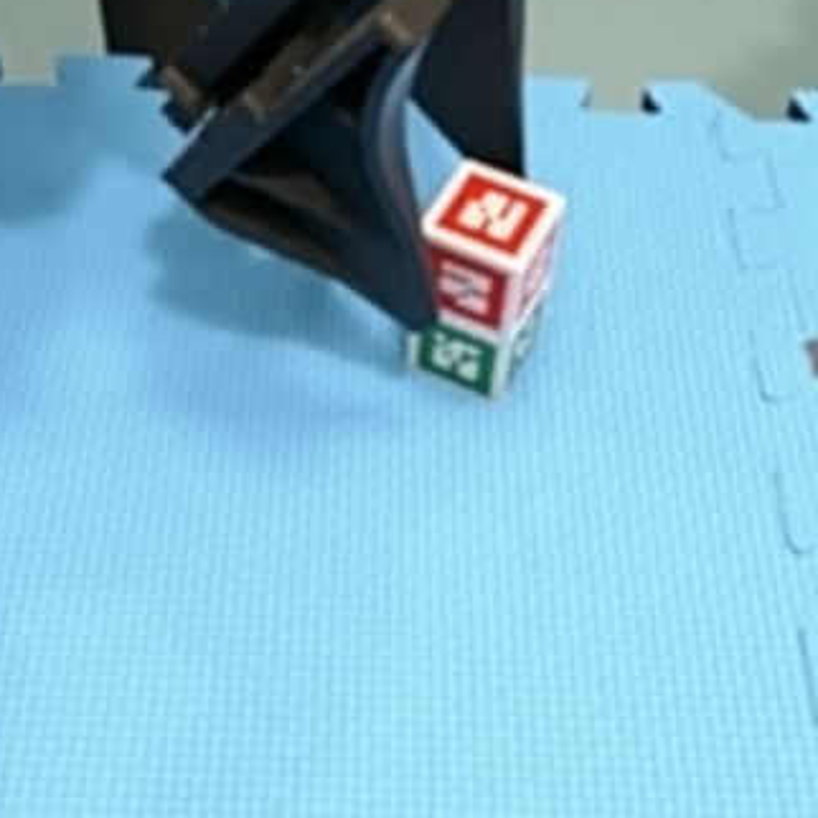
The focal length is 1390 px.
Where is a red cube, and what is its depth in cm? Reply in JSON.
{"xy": [494, 275], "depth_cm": 40.0}
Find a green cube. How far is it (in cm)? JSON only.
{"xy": [468, 364], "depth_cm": 43.7}
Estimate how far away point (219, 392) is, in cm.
44.1
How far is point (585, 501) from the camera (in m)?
0.426
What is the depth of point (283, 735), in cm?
37.5
